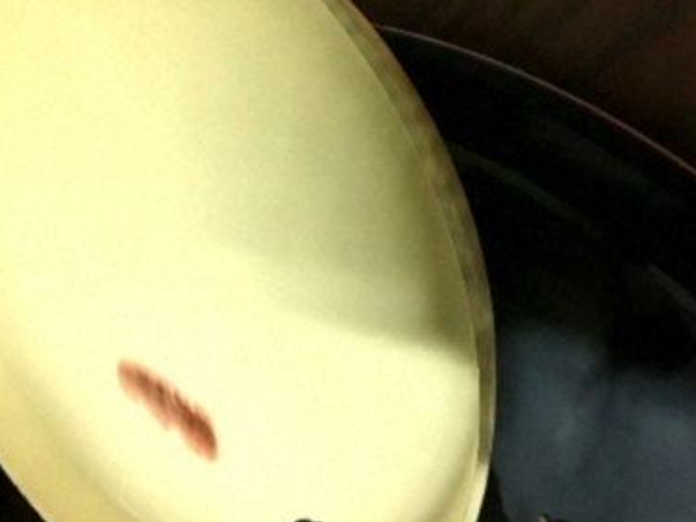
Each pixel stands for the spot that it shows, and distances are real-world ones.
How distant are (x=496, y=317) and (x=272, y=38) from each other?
71 millimetres

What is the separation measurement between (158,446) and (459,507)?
0.10m

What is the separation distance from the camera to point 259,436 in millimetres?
176

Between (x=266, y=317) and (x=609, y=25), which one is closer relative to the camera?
(x=609, y=25)

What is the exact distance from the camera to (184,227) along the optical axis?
0.17 m

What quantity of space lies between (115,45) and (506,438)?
0.398 ft

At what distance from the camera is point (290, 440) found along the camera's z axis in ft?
0.56

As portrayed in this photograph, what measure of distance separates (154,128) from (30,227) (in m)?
0.06

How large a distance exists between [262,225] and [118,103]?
0.153ft

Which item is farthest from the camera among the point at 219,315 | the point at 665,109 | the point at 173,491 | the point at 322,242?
the point at 173,491

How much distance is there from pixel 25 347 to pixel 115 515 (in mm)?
59

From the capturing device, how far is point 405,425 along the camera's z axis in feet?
0.48

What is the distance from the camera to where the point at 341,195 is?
13.6 centimetres

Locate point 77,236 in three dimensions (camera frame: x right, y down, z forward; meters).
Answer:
(-0.071, -0.007, 0.191)

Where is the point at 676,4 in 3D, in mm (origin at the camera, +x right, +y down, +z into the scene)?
(57, -45, 114)

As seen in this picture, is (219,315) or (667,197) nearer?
(667,197)

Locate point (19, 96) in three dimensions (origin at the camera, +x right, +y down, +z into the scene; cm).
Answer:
(-8.3, -4.2, 18.5)

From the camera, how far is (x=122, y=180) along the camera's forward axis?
0.17 metres

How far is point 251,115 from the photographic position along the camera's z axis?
0.469 feet

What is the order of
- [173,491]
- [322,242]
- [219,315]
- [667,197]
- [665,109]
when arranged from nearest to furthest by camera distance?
1. [667,197]
2. [665,109]
3. [322,242]
4. [219,315]
5. [173,491]

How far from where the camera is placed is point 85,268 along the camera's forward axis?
19.4 centimetres

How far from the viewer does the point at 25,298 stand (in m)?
0.22

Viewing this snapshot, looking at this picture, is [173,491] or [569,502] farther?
[173,491]
